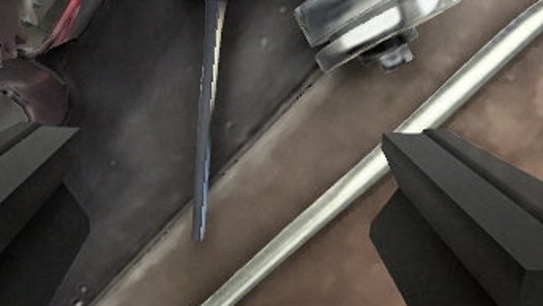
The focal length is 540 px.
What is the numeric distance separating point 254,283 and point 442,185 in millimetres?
119

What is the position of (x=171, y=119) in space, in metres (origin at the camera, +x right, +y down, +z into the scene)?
(-0.034, -0.011, 0.181)

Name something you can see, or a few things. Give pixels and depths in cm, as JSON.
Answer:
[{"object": "silver camshaft", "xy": [374, 3], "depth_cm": 14.1}]

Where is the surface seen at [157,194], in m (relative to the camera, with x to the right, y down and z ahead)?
(-0.041, 0.015, 0.188)

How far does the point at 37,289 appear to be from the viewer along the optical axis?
76 millimetres

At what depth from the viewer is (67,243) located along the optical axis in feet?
0.30

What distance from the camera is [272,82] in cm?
18.0

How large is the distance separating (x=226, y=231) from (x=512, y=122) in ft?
0.33

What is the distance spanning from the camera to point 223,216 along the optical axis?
18.8 centimetres

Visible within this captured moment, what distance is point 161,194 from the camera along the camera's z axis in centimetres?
18.8

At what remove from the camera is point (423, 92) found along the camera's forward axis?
181mm

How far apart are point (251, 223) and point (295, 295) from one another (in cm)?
3.4

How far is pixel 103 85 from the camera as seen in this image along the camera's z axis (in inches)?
6.95

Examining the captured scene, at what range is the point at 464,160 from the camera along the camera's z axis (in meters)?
0.09
